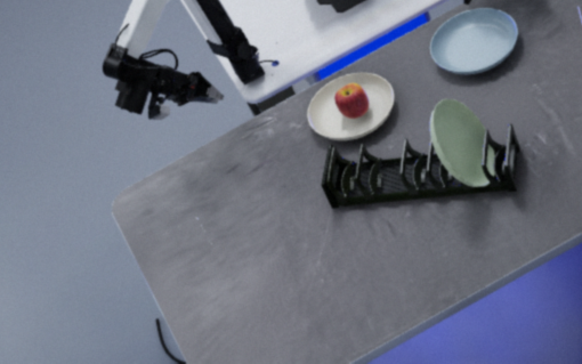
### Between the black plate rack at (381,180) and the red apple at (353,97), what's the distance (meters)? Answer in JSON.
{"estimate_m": 0.22}

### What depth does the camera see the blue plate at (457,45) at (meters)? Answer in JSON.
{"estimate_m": 4.09}

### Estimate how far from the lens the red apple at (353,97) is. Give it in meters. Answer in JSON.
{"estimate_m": 3.99}

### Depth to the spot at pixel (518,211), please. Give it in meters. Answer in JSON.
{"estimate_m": 3.71}

